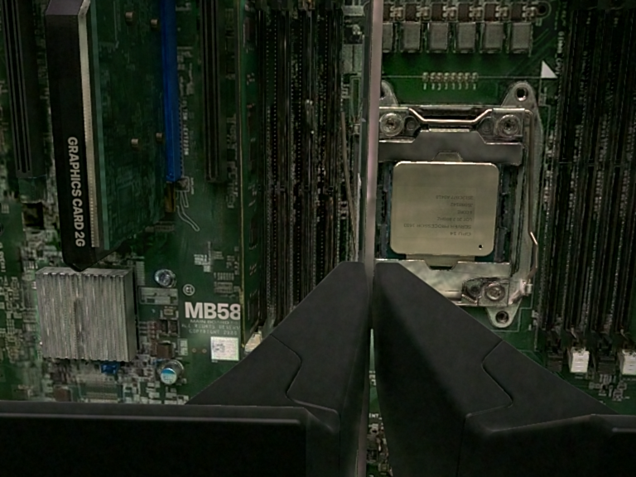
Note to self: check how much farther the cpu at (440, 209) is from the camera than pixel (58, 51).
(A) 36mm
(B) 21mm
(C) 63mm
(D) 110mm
C
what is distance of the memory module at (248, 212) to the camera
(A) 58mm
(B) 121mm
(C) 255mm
C
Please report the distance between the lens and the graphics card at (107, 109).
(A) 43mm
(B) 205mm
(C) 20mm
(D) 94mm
B
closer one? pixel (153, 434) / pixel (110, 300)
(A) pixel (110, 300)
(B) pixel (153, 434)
B
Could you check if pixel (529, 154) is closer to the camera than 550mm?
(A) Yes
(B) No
A
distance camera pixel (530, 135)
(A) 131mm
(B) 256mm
B
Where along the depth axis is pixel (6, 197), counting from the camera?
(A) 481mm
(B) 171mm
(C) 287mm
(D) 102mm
C
